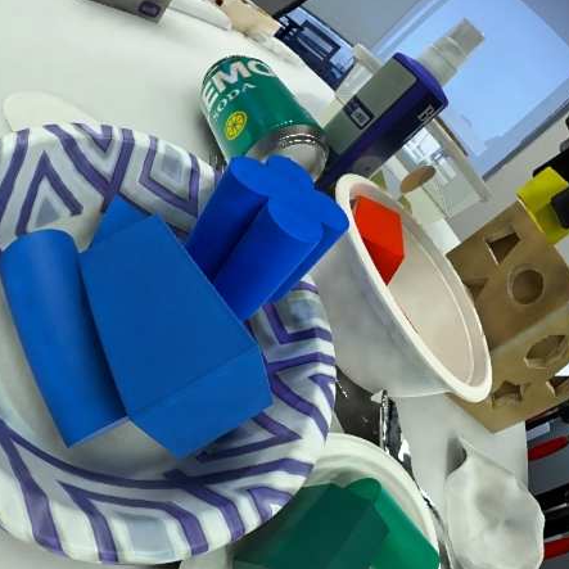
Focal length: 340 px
Depth estimate for the white crumpled tissue seen at (498, 543), please.
Answer:
6.4 in.
Depth estimate for the blue clover block seen at (274, 212), please.
Answer:
3.5 in.
Depth estimate for the spot at (81, 170), please.
Answer:
4.3 in.
Depth estimate for the spot at (505, 406), please.
Answer:
10.3 in.
